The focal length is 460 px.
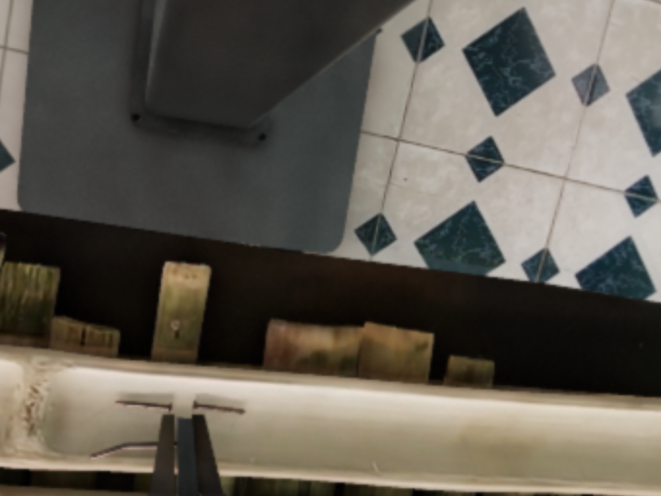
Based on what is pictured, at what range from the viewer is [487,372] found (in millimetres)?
237

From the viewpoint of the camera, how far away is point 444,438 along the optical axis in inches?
8.76

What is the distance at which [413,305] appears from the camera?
0.24 metres

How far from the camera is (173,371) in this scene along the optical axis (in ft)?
0.53

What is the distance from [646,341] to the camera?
300 millimetres

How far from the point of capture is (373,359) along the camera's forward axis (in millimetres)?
214

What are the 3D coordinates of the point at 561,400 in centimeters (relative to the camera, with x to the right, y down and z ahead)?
(8.6, 6.7, 23.7)

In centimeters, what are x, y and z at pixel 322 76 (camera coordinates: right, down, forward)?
(-3.6, -24.2, 73.0)

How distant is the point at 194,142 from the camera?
2.126ft

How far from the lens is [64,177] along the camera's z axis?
0.57 meters
